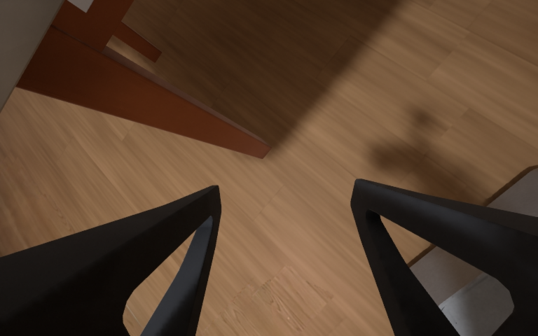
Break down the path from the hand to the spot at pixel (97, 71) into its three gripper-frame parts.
Left: 18.0cm, up: 4.5cm, forward: 15.2cm
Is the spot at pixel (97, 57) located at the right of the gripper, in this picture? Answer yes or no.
No
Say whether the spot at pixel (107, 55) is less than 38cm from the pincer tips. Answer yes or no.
Yes
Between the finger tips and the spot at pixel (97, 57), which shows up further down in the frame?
The finger tips
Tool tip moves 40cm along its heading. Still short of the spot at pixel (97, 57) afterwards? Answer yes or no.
No
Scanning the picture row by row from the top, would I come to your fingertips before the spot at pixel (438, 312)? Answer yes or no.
Yes
